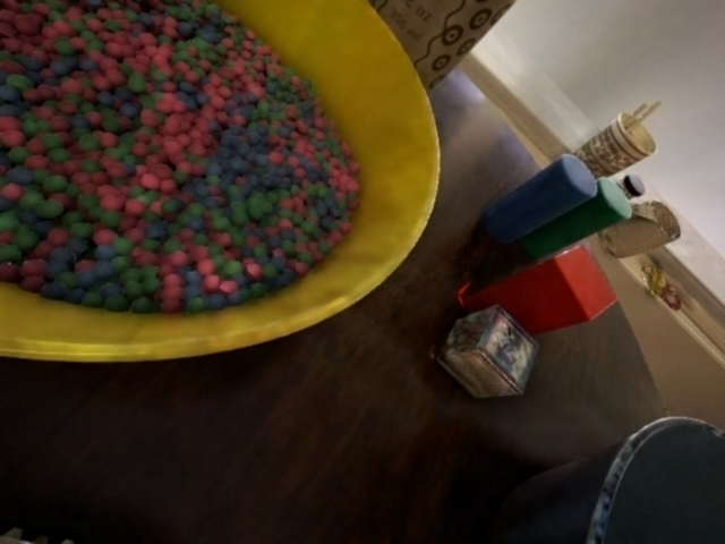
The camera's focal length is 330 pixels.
[request] How far back from point (288, 107) is the blue block at (553, 183) along the optical axis?
[reply] Subtracting the depth of point (288, 107) from that of the blue block at (553, 183) gives 3.6 centimeters.
[request] Range to the red block at (561, 294)?
[reply] From the lens, the red block at (561, 294) is about 14.1 centimeters away.
[request] From where this photo was taken, how far away is the small colorful balls at (114, 273)?
[reply] The small colorful balls at (114, 273) sits 8.8 centimeters from the camera.
[request] From the red block at (561, 294), how far is the patterned cup at (594, 155)?
[reply] As the crow flies, the red block at (561, 294) to the patterned cup at (594, 155) is 59.1 centimeters.
